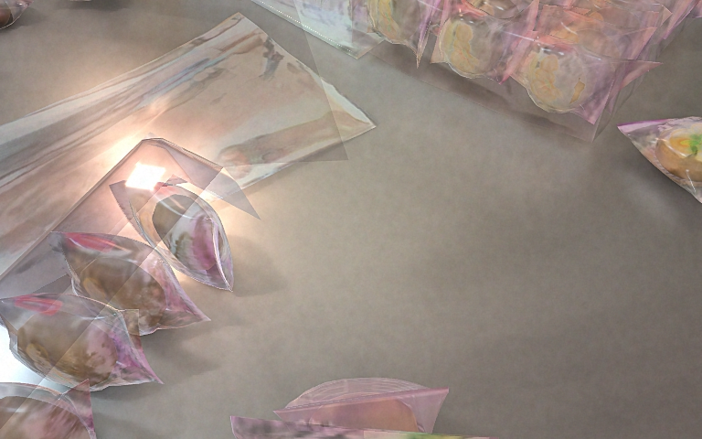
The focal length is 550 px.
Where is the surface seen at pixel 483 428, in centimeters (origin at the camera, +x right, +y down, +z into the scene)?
(7.1, 11.2, 29.6)

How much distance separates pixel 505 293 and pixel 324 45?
32.6 cm

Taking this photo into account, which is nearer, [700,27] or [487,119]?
[487,119]

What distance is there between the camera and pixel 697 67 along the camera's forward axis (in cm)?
51.3

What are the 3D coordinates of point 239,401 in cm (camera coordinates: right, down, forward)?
(-6.3, 10.2, 31.0)

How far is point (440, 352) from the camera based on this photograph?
326 millimetres

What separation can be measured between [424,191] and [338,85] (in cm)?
15.4

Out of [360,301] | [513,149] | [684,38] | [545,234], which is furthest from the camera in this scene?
[684,38]

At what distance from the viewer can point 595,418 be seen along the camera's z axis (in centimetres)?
29.8

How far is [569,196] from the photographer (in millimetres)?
408

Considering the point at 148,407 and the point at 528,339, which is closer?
the point at 148,407

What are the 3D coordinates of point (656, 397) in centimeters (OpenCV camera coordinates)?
(16.8, 9.8, 30.5)

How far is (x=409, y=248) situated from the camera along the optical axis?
379mm

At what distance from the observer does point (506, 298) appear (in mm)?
350

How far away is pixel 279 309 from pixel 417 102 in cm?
23.6

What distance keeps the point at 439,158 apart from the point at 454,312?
14.2cm

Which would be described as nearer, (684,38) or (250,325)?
(250,325)

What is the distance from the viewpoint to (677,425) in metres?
0.294

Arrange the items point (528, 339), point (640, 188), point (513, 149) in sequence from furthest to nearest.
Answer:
1. point (513, 149)
2. point (640, 188)
3. point (528, 339)

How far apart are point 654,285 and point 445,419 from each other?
0.165m

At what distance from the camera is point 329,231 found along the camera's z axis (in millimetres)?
391

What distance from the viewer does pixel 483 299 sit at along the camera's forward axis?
350 millimetres

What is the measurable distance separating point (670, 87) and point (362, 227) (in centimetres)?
31.8
